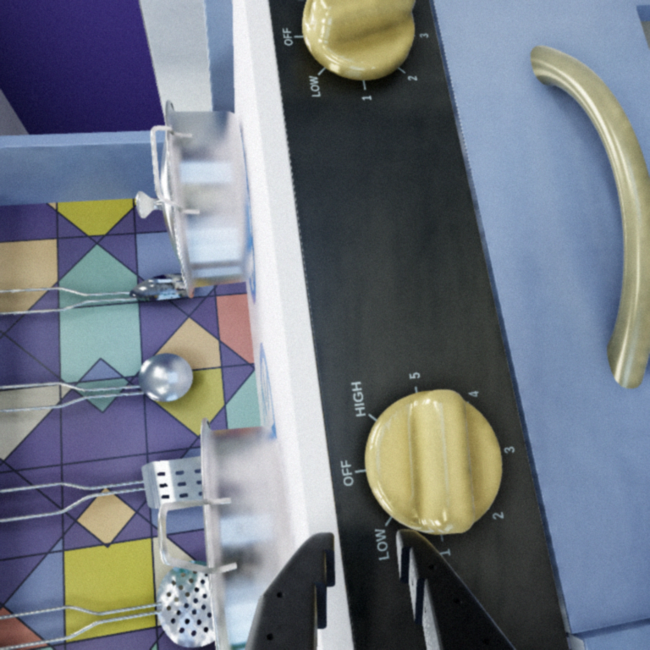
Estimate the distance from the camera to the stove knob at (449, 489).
5.6 in.

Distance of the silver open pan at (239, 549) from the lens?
7.7 in.

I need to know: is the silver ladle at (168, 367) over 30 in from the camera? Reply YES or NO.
NO.

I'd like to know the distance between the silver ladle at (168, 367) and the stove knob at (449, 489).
10.2 in.

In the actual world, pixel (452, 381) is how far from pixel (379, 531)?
1.9 in.

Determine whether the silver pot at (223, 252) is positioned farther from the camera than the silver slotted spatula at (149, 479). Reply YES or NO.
NO.

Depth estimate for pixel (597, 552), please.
6.4 in.

